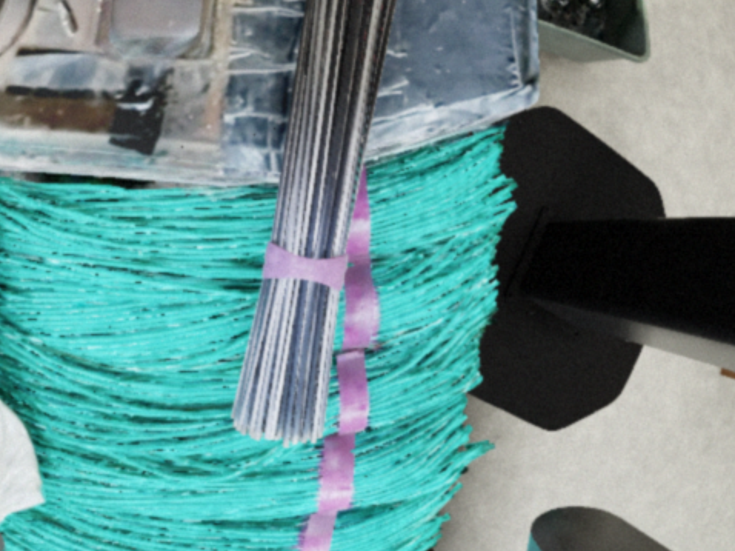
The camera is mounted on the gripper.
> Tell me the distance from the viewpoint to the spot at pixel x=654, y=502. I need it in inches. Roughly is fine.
55
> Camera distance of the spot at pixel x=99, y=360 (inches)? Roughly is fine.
9
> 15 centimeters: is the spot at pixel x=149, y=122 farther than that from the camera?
Yes
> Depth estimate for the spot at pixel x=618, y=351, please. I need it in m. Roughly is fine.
1.00
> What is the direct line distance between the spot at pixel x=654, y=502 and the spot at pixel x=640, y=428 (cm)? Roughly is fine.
27
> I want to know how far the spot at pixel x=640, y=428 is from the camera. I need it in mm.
1355
